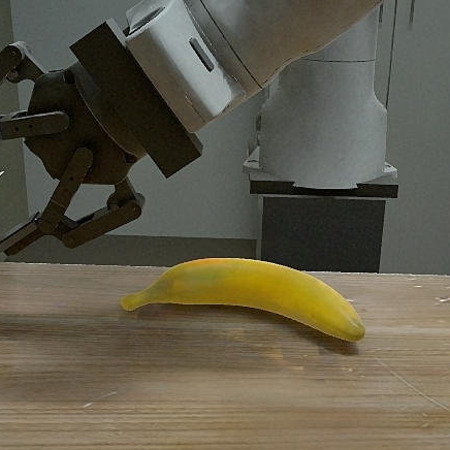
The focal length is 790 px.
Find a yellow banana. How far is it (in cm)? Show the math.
Position in the image: (263, 293)
Opposite edges: (156, 280), (353, 307)
Size in pixels = √((353 - 156)² + (307 - 280)²) = 199 px
Real size ≈ 14.7 cm
Depth = focal length × real size / size in pixels = 790 × 14.7 / 199 = 58.4 cm
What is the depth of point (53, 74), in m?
0.507
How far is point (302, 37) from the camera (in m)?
0.483
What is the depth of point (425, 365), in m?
0.529
